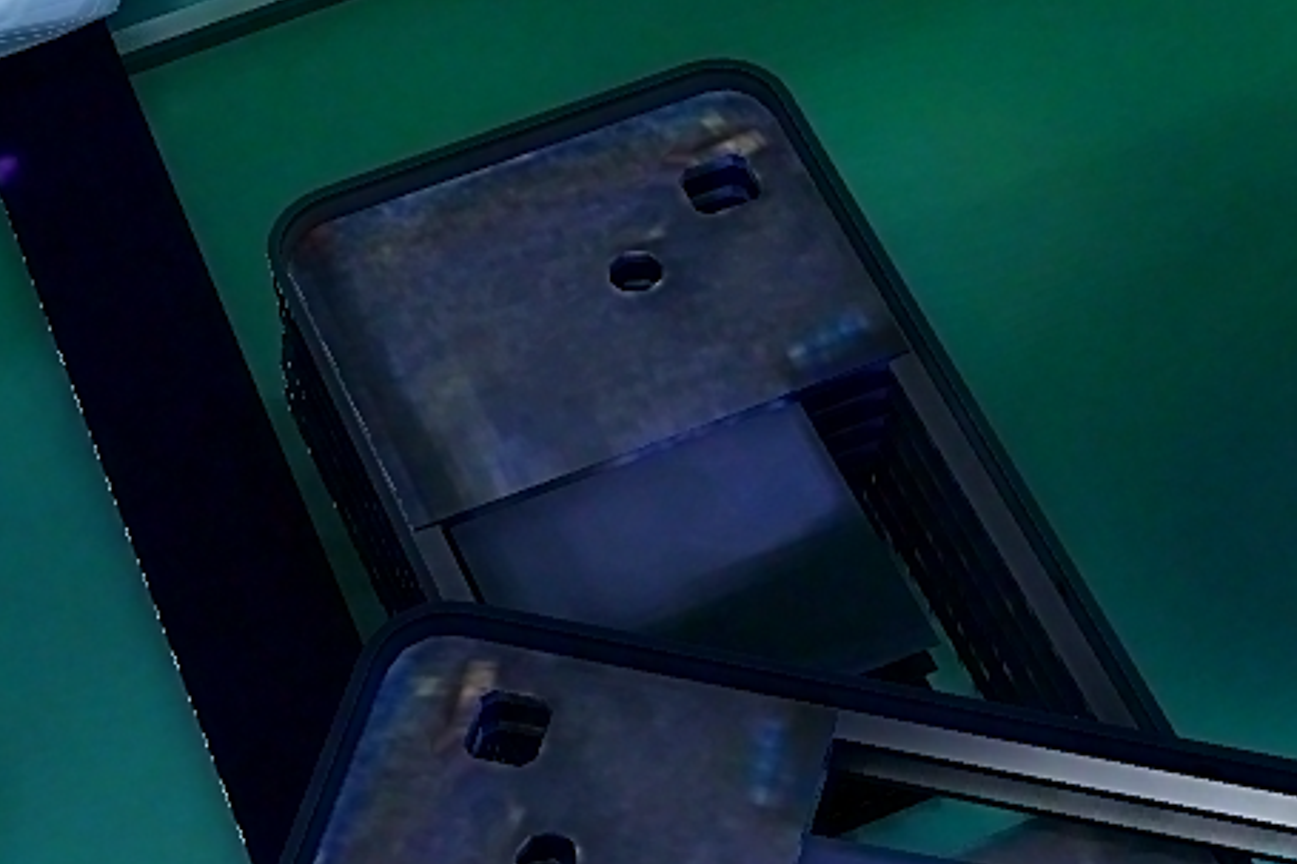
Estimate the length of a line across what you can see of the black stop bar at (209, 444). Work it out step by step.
True span ≈ 2.4 cm
Edge pixels: (108, 484), (270, 422)
Span in pixels = √((270 - 108)² + (484 - 422)²) = 173 px
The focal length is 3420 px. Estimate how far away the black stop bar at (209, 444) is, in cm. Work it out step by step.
Distance from the camera = focal length · true span / span in pixels = 3420 · 2.4 / 173 = 47.4 cm
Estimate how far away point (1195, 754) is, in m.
0.39
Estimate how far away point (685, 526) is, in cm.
42.8
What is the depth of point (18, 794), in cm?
46.7
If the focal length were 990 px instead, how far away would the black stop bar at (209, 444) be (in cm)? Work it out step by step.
Distance from the camera = focal length · true span / span in pixels = 990 · 2.4 / 173 = 13.7 cm
